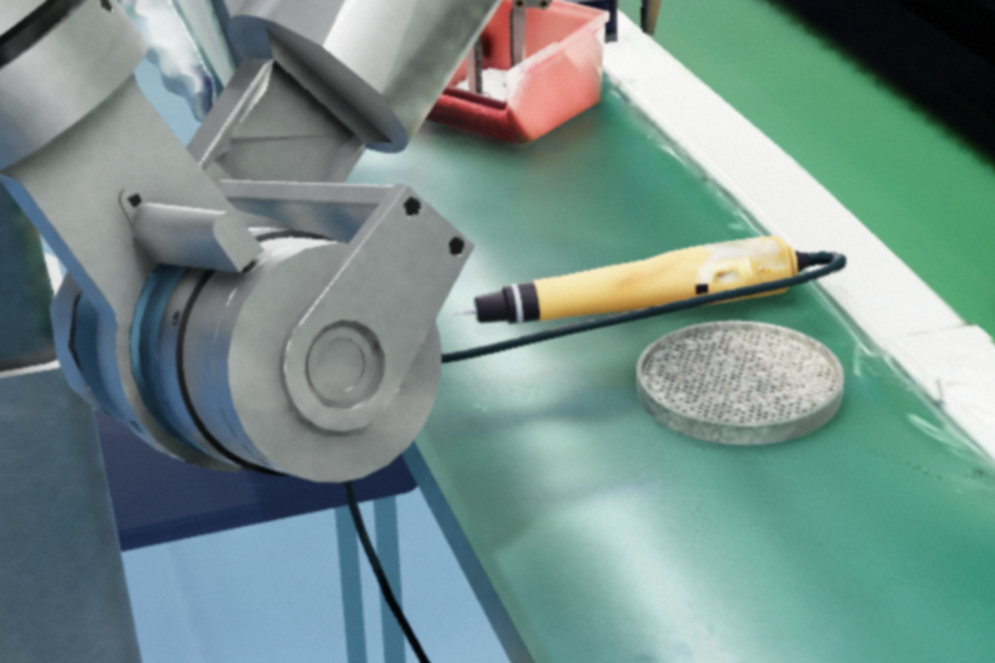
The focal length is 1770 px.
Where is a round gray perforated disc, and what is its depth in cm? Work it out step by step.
Position in the image: (820, 376)
Edge pixels: (636, 382), (842, 382)
Apparent span = 842 - 636 = 206 px
Real span ≈ 12.3 cm
Depth = focal length * real span / apparent span = 1770 * 12.3 / 206 = 105.7 cm
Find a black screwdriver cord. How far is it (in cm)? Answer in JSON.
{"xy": [827, 257], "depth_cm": 113.9}
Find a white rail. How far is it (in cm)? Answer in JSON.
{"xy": [656, 79], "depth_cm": 145.2}
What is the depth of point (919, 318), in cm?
111.9
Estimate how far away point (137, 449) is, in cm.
162.7
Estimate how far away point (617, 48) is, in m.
1.51
